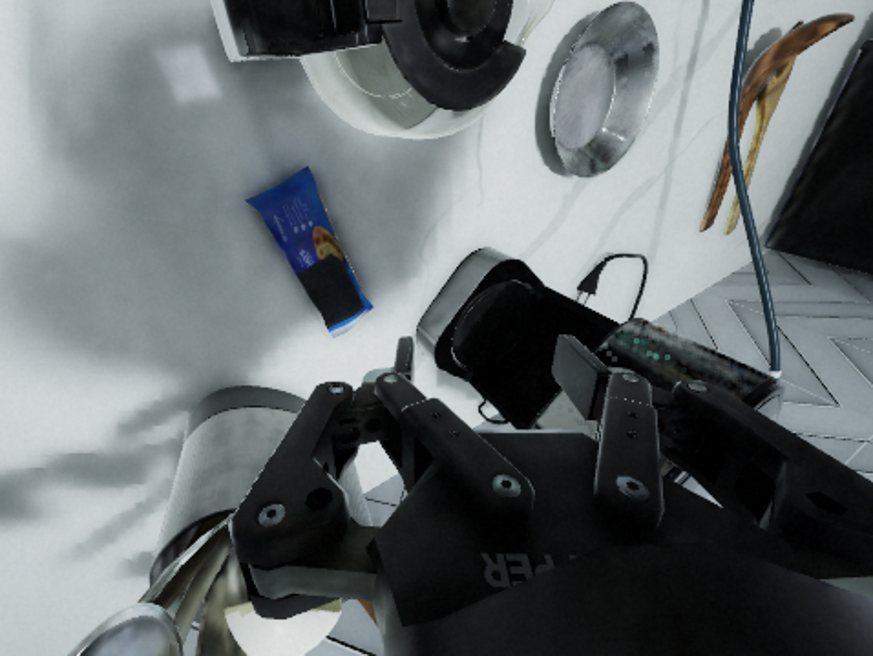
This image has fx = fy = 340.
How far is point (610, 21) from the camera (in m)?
0.293
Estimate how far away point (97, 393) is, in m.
0.262
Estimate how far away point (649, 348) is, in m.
0.215
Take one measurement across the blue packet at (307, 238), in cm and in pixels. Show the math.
Real span: about 13.8 cm
Edge pixels: (277, 184), (354, 325)
Span in the image = sqrt((354 - 277)^2 + (325 - 184)^2) = 161 px
